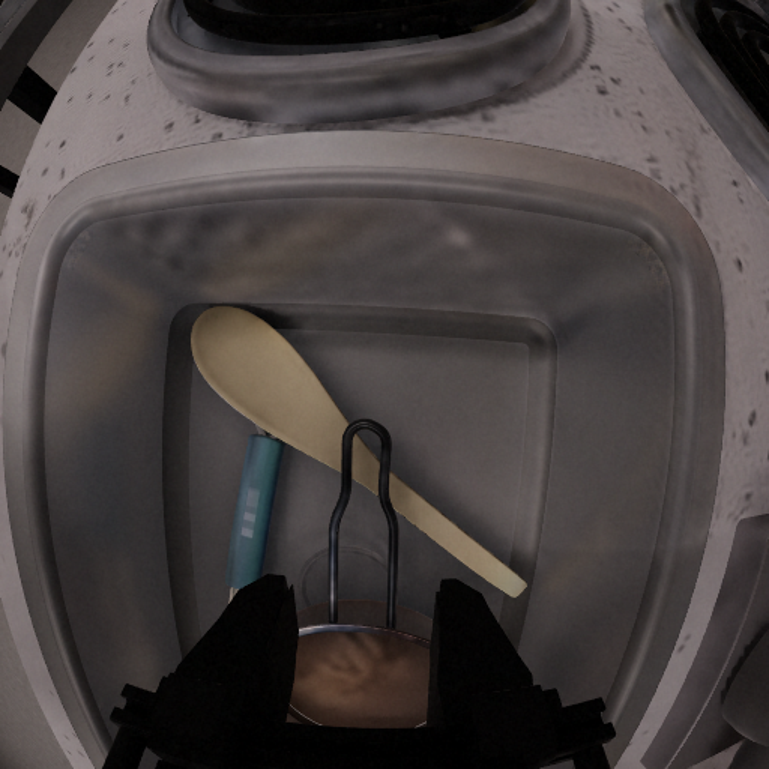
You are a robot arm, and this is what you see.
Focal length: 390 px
Would moving the gripper 2 centimeters in its pointing direction leave it still before the wooden spoon near (287,412)?
1) Yes
2) No
1) Yes
Would moving the gripper 5 centimeters in its pointing direction leave it still before point (628,107)?
1) No
2) Yes
1) No
Would moving the gripper 5 centimeters in its pointing direction leave it still before the teal-handled utensil near (241,562)?
1) No
2) Yes
1) No
